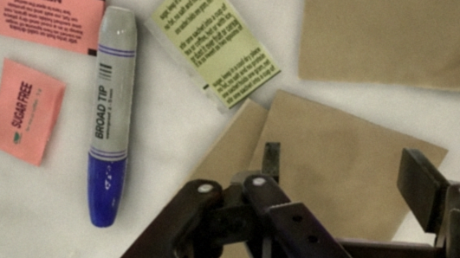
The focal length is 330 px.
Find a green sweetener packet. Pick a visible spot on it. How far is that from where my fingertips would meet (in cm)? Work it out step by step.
Where the fingertips would meet: pixel (337, 159), depth ≈ 16.9 cm
Green sweetener packet: pixel (218, 62), depth ≈ 18.5 cm
Ahead = object depth - fingertip depth = 18.5 - 16.9 = 1.6 cm
Right of the fingertips ≈ -6.3 cm
Down from the fingertips ≈ -5.2 cm
Total distance = sqrt(ahead^2 + right^2 + down^2) = sqrt(1.6^2 + (-6.3)^2 + (-5.2)^2) = 8.3 cm
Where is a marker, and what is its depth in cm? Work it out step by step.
Pixel: (105, 136)
Opposite edges: (106, 161), (120, 7)
Apparent size = sqrt((120 - 106)^2 + (161 - 7)^2) = 155 px
Actual size ≈ 8.6 cm
Distance from the camera = focal length * actual size / apparent size = 330 * 8.6 / 155 = 18.3 cm
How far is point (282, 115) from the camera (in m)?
0.19
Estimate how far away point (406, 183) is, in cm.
15.1
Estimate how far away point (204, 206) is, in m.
0.10
